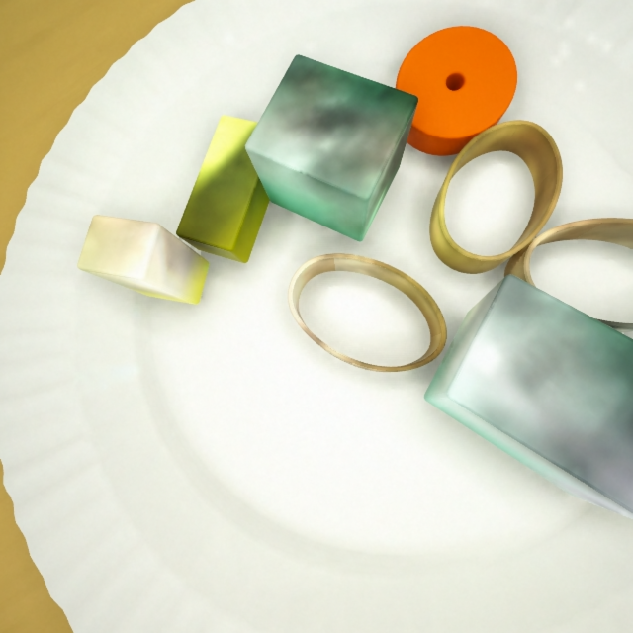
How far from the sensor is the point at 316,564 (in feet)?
0.278

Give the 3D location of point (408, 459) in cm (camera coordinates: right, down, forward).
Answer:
(2.6, 4.1, 9.1)

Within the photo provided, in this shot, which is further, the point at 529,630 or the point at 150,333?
the point at 150,333

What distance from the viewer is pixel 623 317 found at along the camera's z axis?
0.299ft

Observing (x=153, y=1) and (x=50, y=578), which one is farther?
(x=153, y=1)

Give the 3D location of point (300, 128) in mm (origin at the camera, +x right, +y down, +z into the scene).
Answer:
(-4, -46, 78)

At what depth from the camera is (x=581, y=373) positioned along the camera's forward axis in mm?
63

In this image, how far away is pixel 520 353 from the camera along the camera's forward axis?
0.212 feet

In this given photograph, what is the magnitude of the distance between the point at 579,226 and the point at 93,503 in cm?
14.7

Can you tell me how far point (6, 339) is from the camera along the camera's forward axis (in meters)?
0.092

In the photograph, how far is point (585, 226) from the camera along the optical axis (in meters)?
0.087

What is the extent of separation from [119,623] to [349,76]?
0.142 meters

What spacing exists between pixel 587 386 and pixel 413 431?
0.043 meters

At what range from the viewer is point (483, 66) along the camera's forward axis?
93mm

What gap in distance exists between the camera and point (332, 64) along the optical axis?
0.360ft

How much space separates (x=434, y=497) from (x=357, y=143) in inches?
3.75
